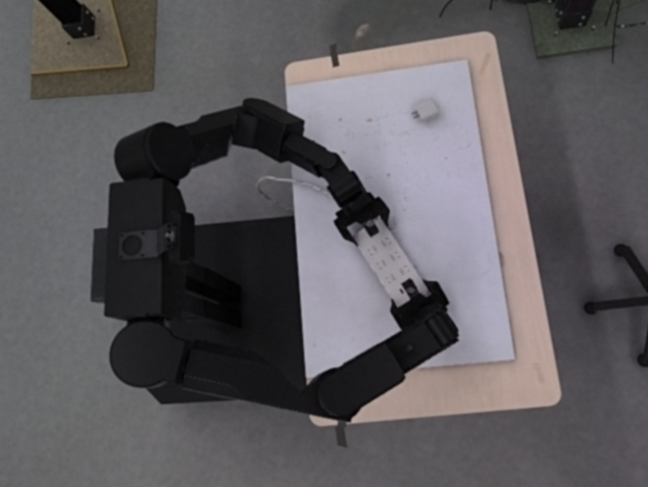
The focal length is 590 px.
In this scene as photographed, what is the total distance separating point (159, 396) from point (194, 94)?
1262 mm

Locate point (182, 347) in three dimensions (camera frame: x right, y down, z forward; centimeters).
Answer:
(-25.7, 18.8, 107.8)

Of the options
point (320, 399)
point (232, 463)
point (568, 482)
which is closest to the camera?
point (320, 399)

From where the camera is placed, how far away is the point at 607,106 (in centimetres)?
221.6

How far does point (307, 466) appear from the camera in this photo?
209.7cm

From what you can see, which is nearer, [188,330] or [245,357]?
[245,357]

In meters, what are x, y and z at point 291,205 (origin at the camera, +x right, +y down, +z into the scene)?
(-0.130, -0.150, 2.325)

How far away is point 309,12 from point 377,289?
1.528 metres

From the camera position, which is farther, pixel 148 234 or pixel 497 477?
pixel 497 477

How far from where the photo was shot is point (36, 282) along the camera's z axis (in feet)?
7.949

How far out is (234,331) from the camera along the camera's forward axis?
1987 mm

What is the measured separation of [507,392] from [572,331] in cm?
80.2

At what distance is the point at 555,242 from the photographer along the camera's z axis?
2134mm

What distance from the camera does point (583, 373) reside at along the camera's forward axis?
2022 millimetres

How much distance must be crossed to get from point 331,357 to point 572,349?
103.5 centimetres

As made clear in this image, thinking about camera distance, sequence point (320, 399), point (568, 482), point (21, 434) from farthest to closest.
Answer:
point (21, 434), point (568, 482), point (320, 399)

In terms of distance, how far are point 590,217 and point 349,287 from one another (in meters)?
1.134

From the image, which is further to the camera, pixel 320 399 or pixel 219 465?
pixel 219 465

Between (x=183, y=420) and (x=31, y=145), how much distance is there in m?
1.370

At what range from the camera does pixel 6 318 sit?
2408mm

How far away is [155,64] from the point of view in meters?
2.570

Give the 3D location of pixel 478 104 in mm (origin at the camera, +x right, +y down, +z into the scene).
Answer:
(411, -372, 1558)

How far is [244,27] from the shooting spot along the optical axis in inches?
100.09
